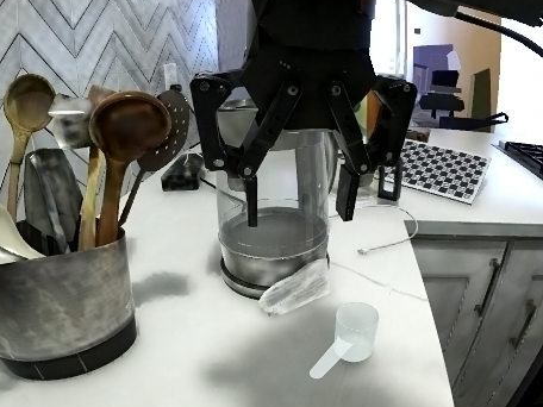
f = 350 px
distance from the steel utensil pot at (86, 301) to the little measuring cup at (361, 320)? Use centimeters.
Approximately 28.7 cm.
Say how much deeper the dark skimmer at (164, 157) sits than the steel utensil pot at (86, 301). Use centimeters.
Approximately 5.1 cm.
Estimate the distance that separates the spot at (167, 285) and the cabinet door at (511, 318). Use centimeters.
Approximately 80.2 cm.
